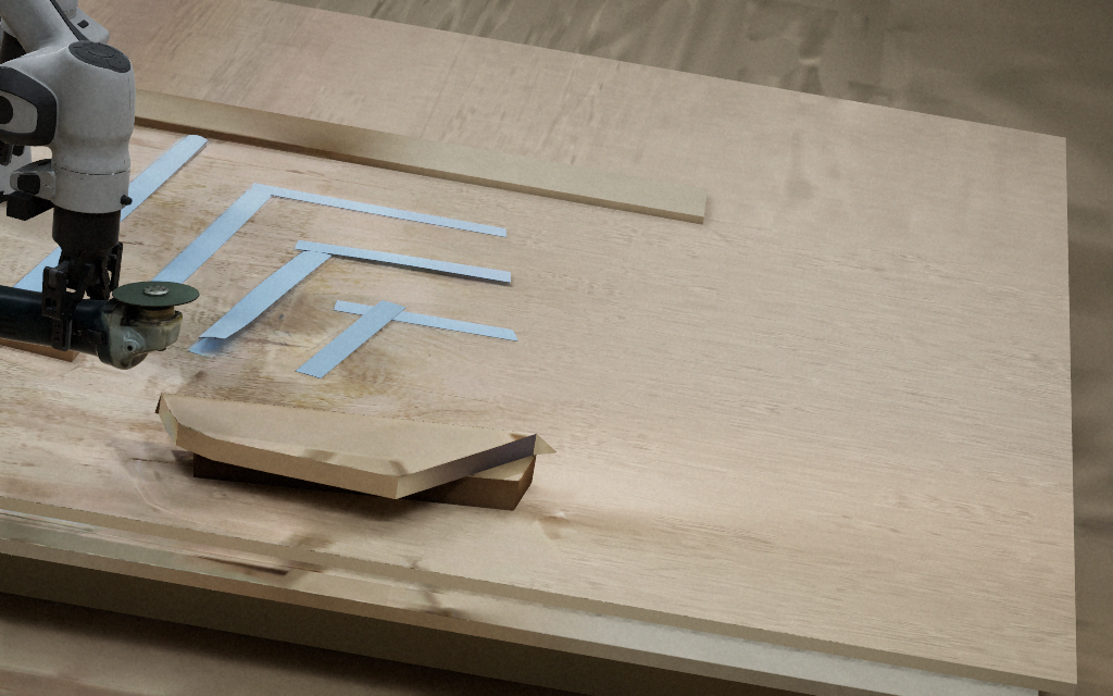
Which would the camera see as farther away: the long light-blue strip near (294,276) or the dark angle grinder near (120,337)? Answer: The long light-blue strip is more distant.
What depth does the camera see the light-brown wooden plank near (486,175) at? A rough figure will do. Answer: Around 17 feet.
